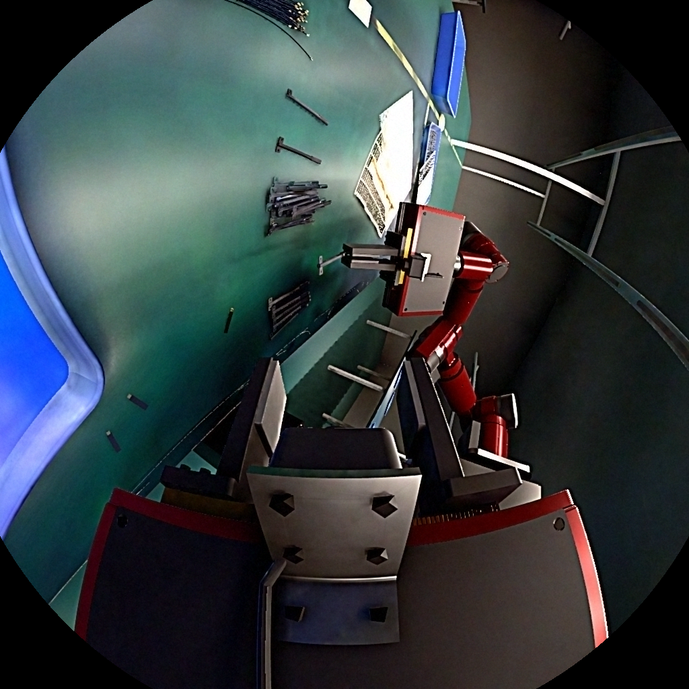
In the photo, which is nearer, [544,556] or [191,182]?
[544,556]

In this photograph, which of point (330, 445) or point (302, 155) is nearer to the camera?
point (330, 445)

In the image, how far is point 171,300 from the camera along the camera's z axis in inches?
7.85

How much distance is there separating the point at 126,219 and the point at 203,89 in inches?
4.68

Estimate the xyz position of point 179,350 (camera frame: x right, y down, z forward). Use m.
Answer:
(-0.157, 0.005, 0.227)

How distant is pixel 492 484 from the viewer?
6.7cm

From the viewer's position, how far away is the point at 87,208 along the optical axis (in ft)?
0.328

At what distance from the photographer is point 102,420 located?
0.157 m

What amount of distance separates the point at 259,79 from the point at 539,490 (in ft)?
2.637

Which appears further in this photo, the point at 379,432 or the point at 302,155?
the point at 302,155

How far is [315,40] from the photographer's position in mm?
168

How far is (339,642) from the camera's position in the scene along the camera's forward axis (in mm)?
32

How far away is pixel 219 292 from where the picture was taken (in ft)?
0.826

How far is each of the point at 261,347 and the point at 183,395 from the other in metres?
0.136

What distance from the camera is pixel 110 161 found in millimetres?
98

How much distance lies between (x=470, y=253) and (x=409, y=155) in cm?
45.0

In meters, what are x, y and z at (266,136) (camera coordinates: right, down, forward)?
(-0.078, -0.207, 0.208)
